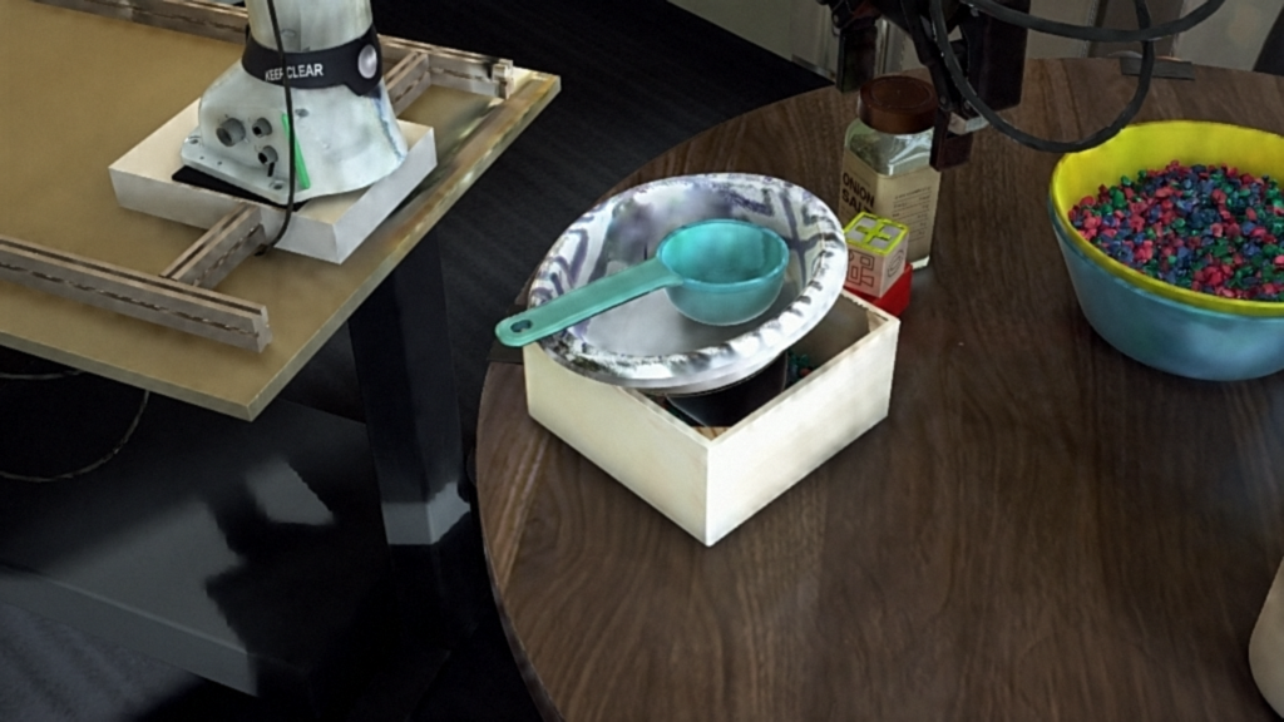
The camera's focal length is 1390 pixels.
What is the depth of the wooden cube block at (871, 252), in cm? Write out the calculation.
Physical size ≈ 4.1 cm
Edges: (860, 290), (883, 218)
Size in the image = √((883 - 860)² + (290 - 218)²) = 76 px
Depth = focal length · physical size / size in the image = 1390 · 4.1 / 76 = 75.0 cm
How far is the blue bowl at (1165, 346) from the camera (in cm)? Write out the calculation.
Physical size ≈ 11.8 cm
Edges: (1065, 262), (1273, 372)
Size in the image = √((1273 - 1065)² + (372 - 262)²) = 235 px
Depth = focal length · physical size / size in the image = 1390 · 11.8 / 235 = 69.8 cm
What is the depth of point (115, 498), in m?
1.835
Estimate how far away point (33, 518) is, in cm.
180.8
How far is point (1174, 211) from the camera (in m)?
0.773
